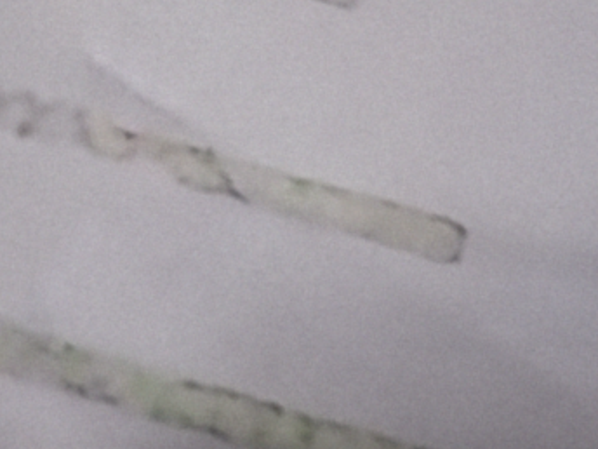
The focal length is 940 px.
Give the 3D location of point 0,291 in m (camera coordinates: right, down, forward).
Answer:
(-0.055, 0.012, 0.172)

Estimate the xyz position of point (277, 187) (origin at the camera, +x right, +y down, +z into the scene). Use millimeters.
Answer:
(-4, -7, 182)

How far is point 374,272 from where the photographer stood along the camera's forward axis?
0.18 m

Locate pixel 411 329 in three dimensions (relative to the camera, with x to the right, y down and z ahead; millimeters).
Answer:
(20, 19, 177)

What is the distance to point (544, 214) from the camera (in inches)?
7.29

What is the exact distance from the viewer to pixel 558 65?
194 millimetres

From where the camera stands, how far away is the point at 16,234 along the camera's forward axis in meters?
0.17

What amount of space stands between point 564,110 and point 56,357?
110 millimetres

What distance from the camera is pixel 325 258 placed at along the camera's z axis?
7.05 inches

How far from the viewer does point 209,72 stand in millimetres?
187

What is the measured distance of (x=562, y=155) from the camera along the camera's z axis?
0.19 metres

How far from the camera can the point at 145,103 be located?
7.25 inches

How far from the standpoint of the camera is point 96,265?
0.17m
